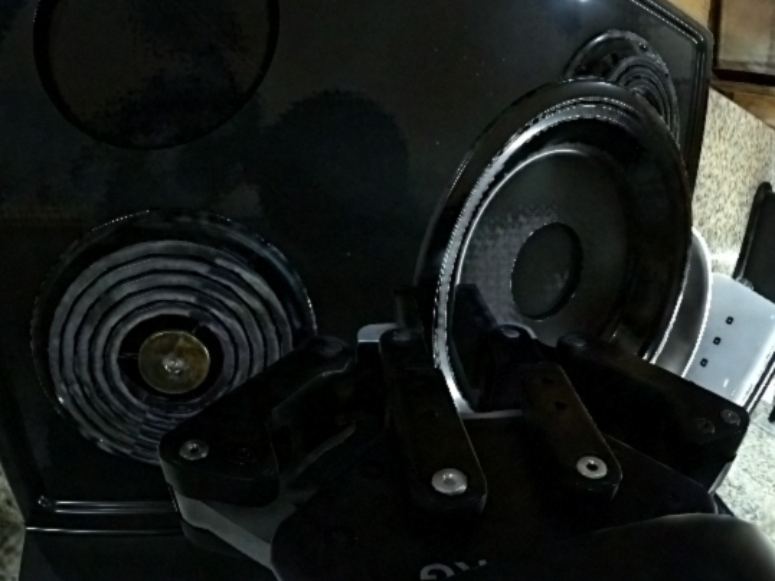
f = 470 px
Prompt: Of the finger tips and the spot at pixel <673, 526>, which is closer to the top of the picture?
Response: The finger tips

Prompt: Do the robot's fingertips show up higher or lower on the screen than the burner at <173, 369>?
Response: Higher

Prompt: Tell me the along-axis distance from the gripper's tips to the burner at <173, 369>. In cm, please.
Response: Approx. 12.1 centimetres

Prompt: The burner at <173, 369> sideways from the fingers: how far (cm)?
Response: 16.5 centimetres to the left

